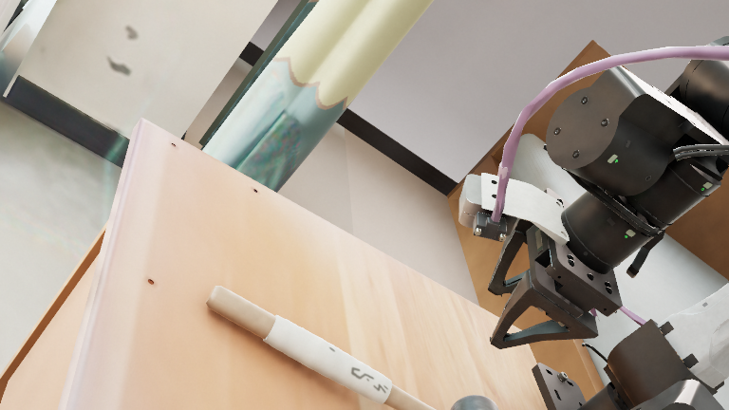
The rubber mallet at pixel [239, 308]: less than 300 mm from camera? Reply YES or NO. Answer: NO
The surface at [348, 293] is it farther from camera than the surface at [255, 176]? Reply YES or NO. Answer: NO
Under 400 mm from the camera, the surface at [488, 183]? Reply YES or NO. Answer: NO
